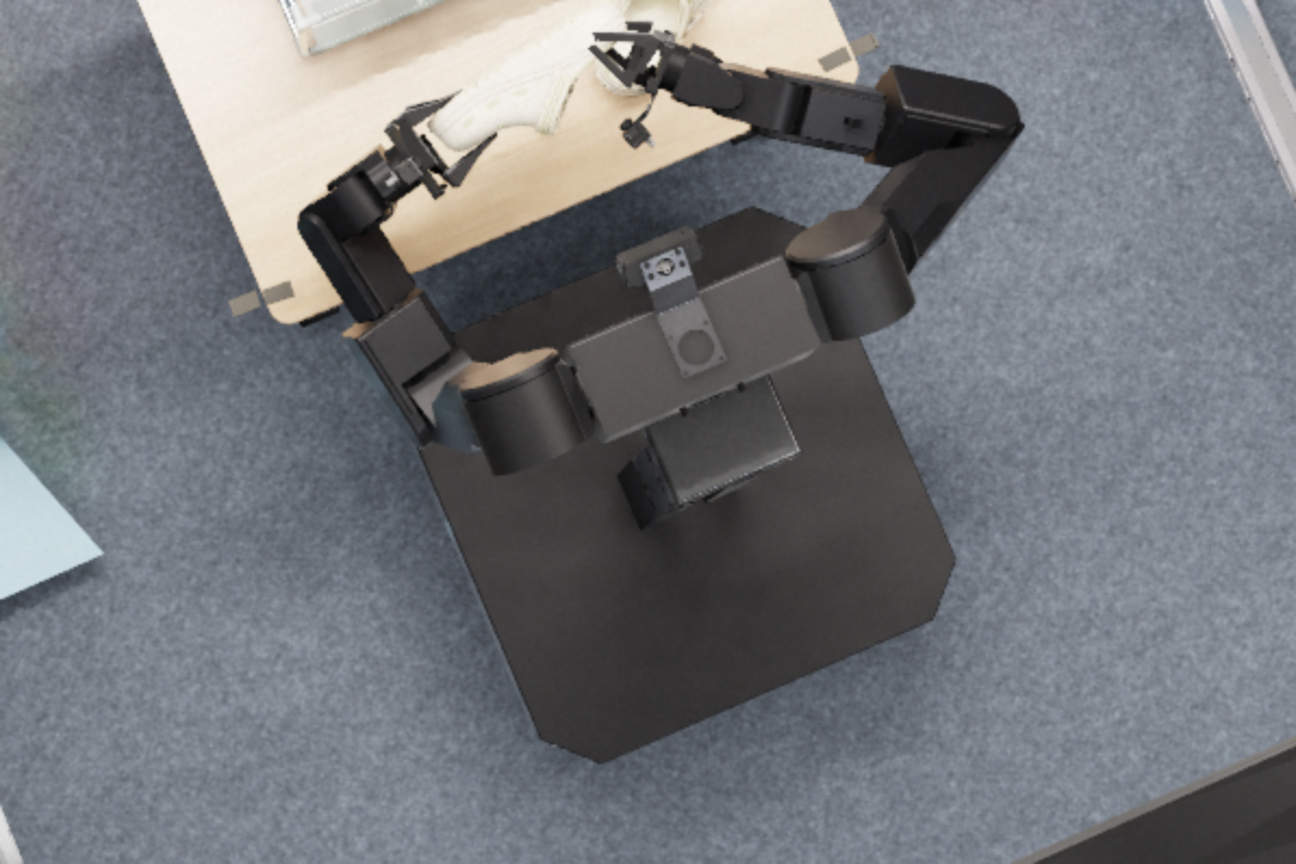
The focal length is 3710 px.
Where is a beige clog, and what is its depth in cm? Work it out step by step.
Pixel: (526, 79)
Edge pixels: (512, 51), (559, 124)
Size in the image = sqrt((559 - 512)^2 + (124 - 51)^2) = 87 px
Real size: about 10.2 cm
Depth = focal length * real size / size in the image = 3710 * 10.2 / 87 = 435.0 cm
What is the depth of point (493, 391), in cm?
407.5
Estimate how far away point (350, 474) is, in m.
5.187
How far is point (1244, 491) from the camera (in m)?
5.232
